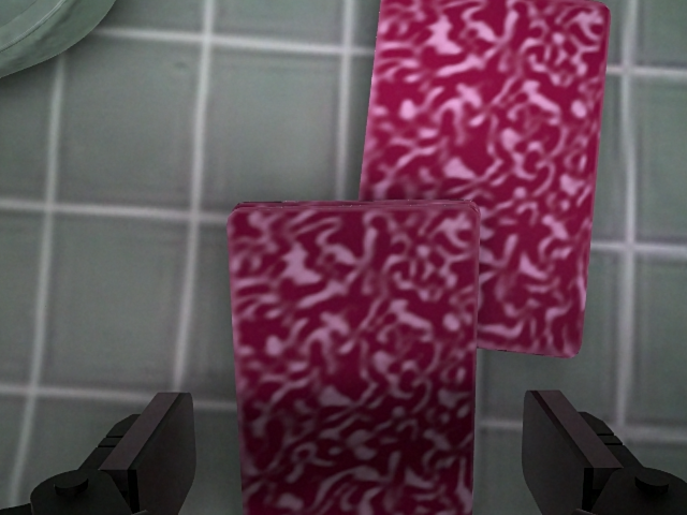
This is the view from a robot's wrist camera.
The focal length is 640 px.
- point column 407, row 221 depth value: 5.7 inches.
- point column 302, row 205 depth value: 5.7 inches.
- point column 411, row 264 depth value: 5.7 inches.
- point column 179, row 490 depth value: 5.3 inches.
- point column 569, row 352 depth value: 6.0 inches.
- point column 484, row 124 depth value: 6.1 inches.
